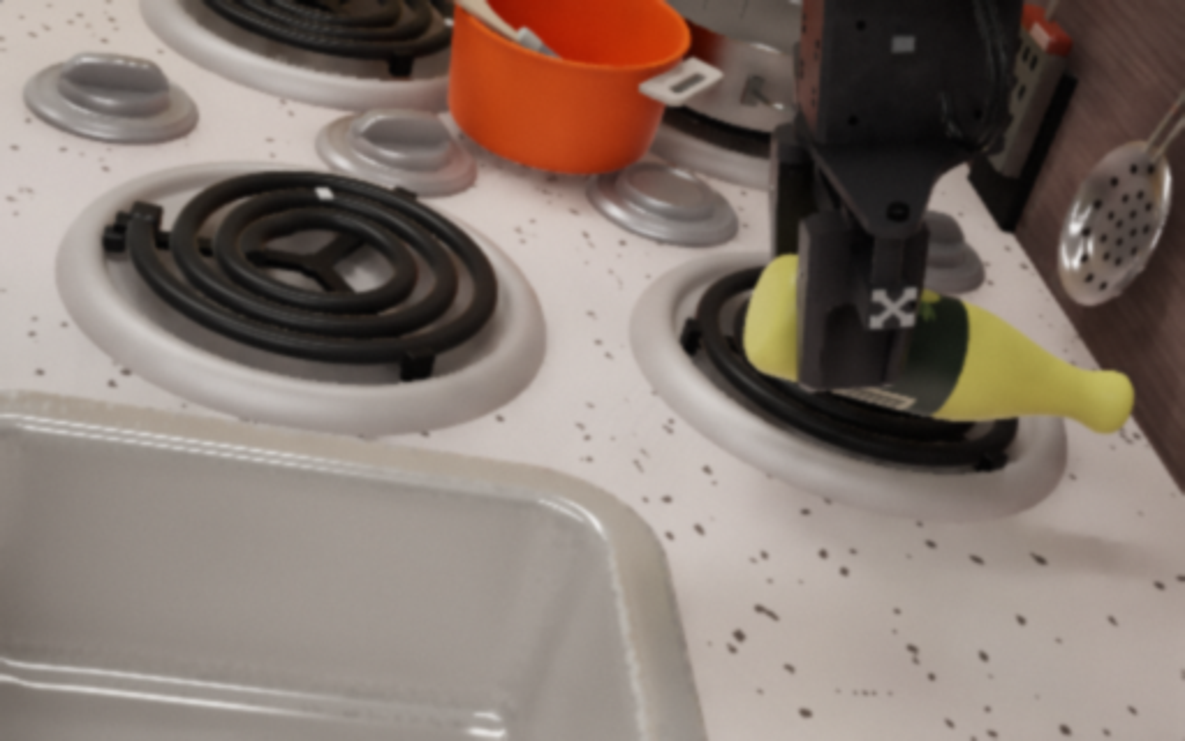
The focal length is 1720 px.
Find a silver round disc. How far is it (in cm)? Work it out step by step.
Location: (688, 204)
Edge pixels: (586, 184), (738, 222)
Span in the image = sqrt((738 - 586)^2 + (222 - 184)^2) = 157 px
Real span: about 5.5 cm
Depth = focal length * real span / span in the image = 1720 * 5.5 / 157 = 60.3 cm
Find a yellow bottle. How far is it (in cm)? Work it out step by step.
Location: (980, 376)
Edge pixels: (977, 421), (1004, 320)
Span in the image = sqrt((1004 - 977)^2 + (421 - 320)^2) = 105 px
Real span: about 2.8 cm
Depth = focal length * real span / span in the image = 1720 * 2.8 / 105 = 45.9 cm
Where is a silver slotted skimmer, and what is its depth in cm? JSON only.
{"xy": [1123, 195], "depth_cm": 58.0}
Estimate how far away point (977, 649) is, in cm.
43.3
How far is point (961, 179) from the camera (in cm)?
70.7
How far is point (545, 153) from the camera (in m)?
0.59
